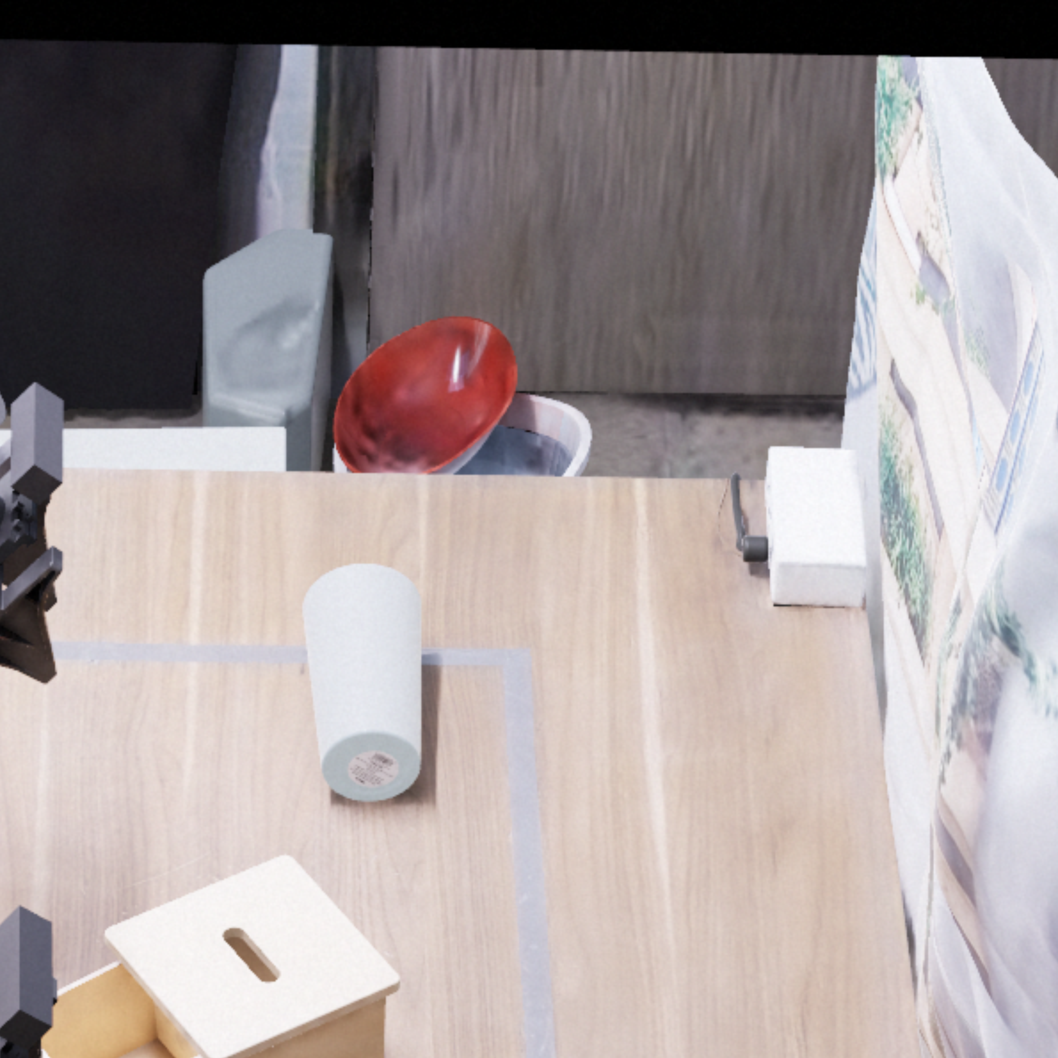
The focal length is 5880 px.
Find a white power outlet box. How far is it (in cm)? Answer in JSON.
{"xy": [815, 553], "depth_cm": 449.1}
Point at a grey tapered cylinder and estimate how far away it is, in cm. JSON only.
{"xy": [342, 628], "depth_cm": 434.0}
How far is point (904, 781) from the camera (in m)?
4.289
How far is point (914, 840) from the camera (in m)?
4.240
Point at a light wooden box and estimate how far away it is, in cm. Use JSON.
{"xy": [214, 959], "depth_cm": 400.6}
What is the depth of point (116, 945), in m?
4.012
